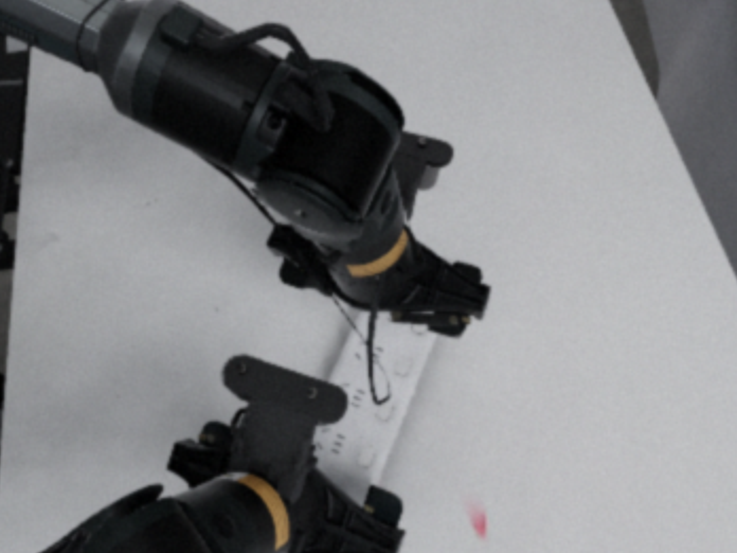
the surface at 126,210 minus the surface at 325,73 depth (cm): 35.6
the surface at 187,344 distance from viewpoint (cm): 55.8
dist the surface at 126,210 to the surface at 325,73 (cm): 42.8
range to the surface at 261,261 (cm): 59.6
